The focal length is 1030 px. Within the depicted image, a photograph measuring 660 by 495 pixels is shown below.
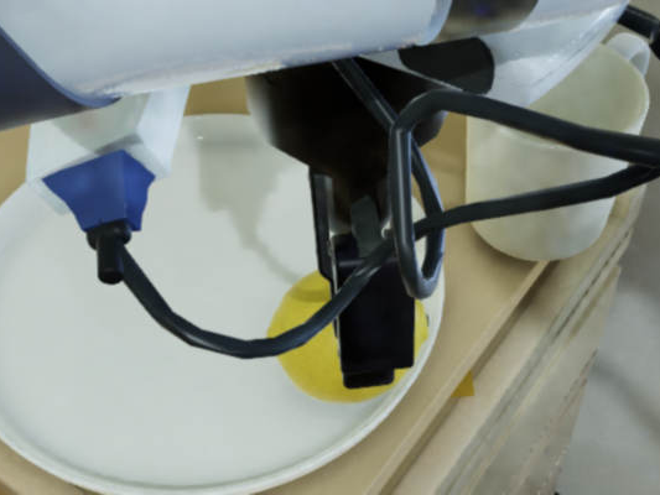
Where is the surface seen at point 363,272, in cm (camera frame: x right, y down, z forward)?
(1.0, 0.7, 29.7)

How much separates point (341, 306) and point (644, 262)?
61.4 centimetres

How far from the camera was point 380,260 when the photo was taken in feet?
0.97

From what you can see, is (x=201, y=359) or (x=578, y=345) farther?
(x=578, y=345)

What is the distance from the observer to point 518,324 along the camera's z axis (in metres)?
0.60

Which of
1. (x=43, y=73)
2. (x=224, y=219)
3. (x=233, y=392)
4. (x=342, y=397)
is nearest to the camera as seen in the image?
(x=43, y=73)

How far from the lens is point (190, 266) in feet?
1.91

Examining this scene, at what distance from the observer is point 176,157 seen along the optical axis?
2.105 ft

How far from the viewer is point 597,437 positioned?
1046mm

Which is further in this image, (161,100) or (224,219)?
(224,219)

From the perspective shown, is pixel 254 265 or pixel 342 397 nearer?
pixel 342 397

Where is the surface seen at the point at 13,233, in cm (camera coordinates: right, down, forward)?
(-18.3, -0.8, 59.9)

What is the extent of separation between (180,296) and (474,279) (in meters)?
0.17

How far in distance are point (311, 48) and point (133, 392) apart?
0.36 metres

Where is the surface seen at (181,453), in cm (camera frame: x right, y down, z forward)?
(-7.2, 10.0, 50.4)

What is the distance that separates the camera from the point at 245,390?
1.728 feet

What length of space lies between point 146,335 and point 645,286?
1.582ft

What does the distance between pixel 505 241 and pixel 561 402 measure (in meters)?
0.23

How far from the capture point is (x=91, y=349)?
546 mm

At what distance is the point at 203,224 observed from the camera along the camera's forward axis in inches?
23.76

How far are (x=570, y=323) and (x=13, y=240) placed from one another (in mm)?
340

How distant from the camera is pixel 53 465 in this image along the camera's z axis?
48.6 centimetres

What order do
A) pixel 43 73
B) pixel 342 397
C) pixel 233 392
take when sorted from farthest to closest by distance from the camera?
pixel 233 392
pixel 342 397
pixel 43 73
